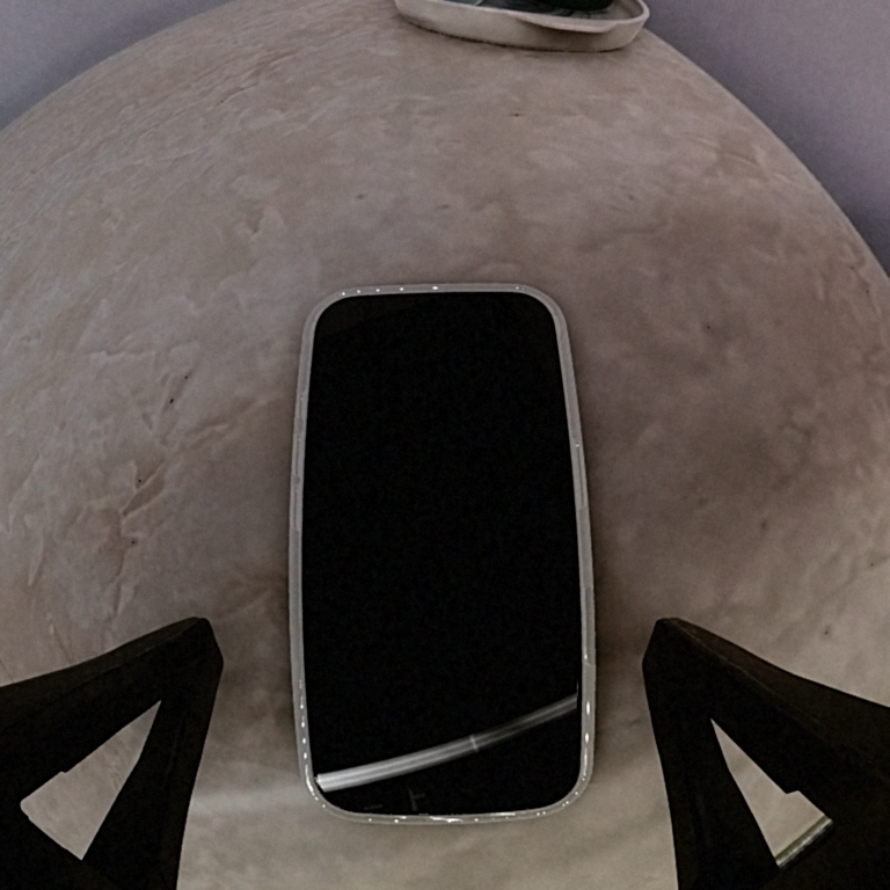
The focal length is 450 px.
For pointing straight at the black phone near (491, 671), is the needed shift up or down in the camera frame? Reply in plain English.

It's down.

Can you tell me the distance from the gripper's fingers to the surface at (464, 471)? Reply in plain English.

About 4.8 centimetres straight-line.

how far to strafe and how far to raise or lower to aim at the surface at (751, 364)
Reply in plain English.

The move is 11.5 centimetres right and 5.2 centimetres up.

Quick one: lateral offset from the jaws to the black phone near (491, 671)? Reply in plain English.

Probably 1.5 centimetres right.

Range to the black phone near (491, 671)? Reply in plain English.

The black phone near (491, 671) sits about 9.9 centimetres away.

